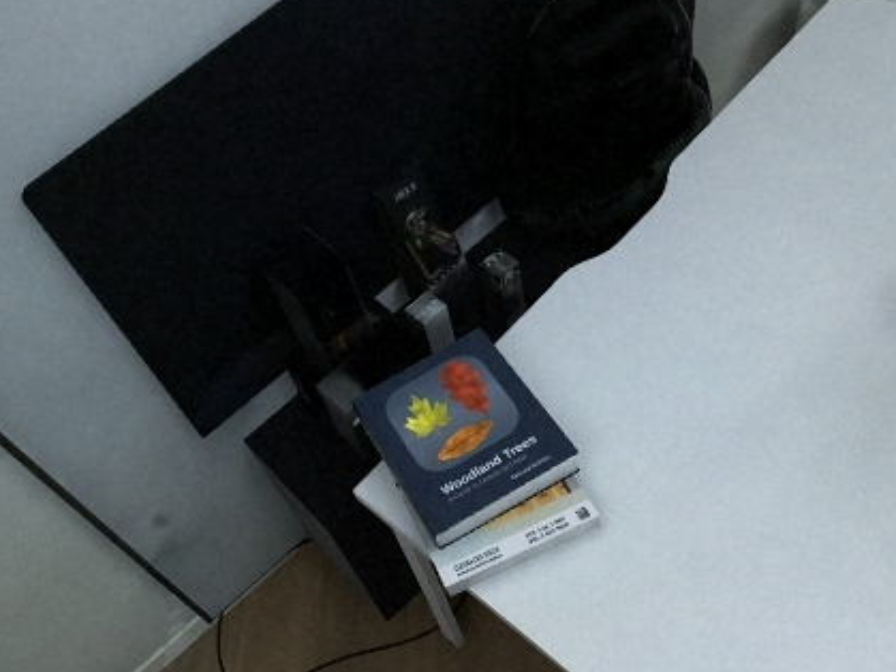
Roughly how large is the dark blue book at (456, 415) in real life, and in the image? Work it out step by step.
Physical size ≈ 24.0 cm
Edge pixels: (423, 359), (512, 509)
Apparent size = √((512 − 423)² + (509 − 359)²) = 174 px
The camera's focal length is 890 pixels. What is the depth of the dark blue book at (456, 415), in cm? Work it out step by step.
Distance from the camera = focal length × physical size ÷ apparent size = 890 × 24.0 ÷ 174 = 122.8 cm
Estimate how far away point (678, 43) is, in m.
1.386
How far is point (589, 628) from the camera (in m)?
1.059
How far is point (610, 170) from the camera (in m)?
1.433
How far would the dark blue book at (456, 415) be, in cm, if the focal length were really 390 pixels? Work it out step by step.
Distance from the camera = focal length × physical size ÷ apparent size = 390 × 24.0 ÷ 174 = 53.8 cm
